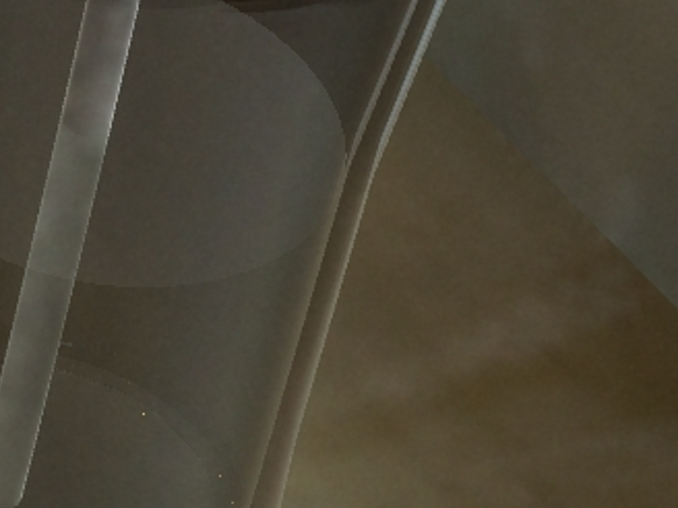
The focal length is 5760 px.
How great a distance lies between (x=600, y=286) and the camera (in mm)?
770

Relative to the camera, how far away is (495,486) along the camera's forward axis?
0.735m

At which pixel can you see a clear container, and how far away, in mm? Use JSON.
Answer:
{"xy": [38, 186], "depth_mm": 631}

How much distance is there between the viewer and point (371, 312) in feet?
2.482

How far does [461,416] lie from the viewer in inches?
29.31

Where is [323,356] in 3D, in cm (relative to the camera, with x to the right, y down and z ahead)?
(-0.2, 1.3, 74.8)

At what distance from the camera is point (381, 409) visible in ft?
2.435

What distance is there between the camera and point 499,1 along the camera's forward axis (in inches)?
30.87

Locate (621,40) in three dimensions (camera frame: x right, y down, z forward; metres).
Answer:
(0.037, -0.028, 0.765)

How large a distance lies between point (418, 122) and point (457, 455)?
0.220 feet

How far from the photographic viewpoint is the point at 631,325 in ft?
2.511

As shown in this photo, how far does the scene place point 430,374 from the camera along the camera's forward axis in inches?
29.51
